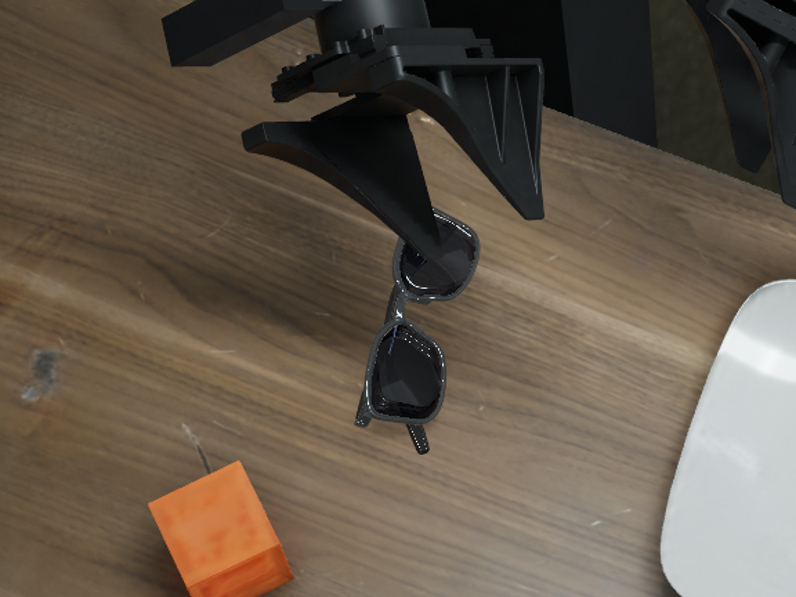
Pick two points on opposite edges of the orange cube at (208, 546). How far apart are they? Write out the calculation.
Actual size: about 5.3 cm
Opposite edges: (175, 562), (267, 519)
Apparent size = sqrt((267 - 175)^2 + (562 - 519)^2) = 102 px
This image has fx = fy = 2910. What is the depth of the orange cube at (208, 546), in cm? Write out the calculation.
Distance = focal length * actual size / apparent size = 2910 * 5.3 / 102 = 151.2 cm
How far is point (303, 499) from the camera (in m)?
1.597
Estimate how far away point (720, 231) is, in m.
1.651
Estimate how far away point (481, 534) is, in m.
1.581
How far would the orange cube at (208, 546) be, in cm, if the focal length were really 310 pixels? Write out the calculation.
Distance = focal length * actual size / apparent size = 310 * 5.3 / 102 = 16.1 cm
